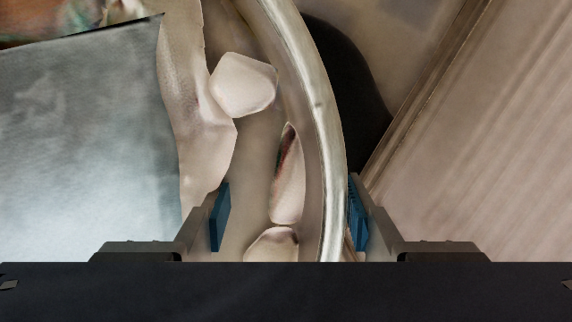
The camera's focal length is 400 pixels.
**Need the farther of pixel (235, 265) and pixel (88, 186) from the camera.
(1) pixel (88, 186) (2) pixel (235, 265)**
1

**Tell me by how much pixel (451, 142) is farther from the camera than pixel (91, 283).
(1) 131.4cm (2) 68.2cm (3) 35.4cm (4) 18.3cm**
4

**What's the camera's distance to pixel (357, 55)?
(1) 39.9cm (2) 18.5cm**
1

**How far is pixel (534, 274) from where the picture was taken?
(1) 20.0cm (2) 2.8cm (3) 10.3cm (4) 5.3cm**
3

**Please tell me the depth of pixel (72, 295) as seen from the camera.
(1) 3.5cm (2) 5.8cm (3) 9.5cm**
3

